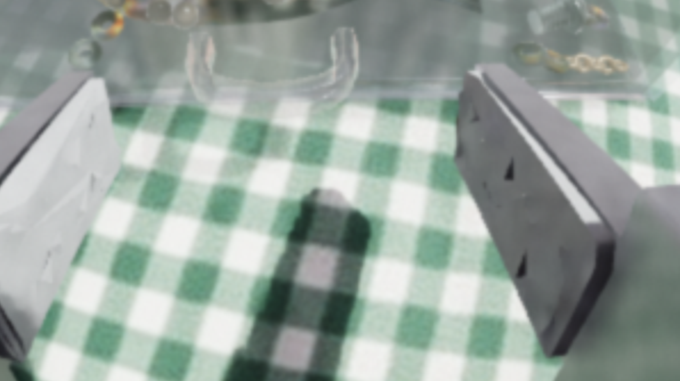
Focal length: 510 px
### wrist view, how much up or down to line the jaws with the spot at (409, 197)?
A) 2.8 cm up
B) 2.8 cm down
B)

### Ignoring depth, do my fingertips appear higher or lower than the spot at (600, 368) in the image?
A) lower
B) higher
B)

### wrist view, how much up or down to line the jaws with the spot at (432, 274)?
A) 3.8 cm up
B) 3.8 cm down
B)

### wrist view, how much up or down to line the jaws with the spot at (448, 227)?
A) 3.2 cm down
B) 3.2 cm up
A)

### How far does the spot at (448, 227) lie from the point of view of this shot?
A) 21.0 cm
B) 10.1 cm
B)

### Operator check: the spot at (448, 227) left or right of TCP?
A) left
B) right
B)

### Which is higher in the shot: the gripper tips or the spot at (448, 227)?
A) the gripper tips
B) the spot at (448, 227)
A)

